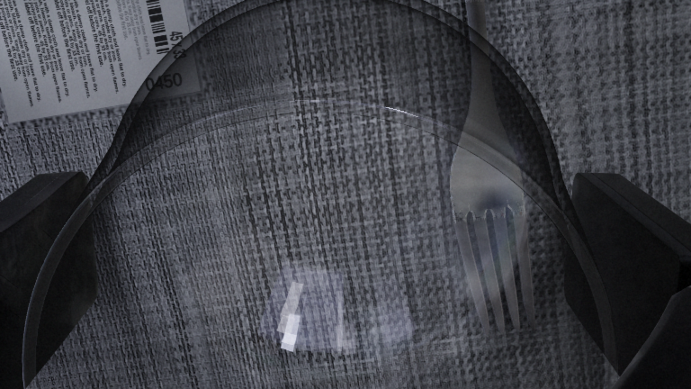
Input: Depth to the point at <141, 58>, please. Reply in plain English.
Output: That's 22.7 cm.
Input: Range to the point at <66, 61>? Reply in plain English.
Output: Approximately 22.8 cm.
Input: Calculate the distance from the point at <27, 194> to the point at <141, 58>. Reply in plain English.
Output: That's roughly 13.1 cm.
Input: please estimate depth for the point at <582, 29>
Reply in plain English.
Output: Maybe 22.2 cm.
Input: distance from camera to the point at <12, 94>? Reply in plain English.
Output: Somewhere near 23.1 cm.
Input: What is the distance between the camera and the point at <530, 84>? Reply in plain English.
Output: About 22.7 cm.
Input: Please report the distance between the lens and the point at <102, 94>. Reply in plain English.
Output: 23.0 cm, roughly.
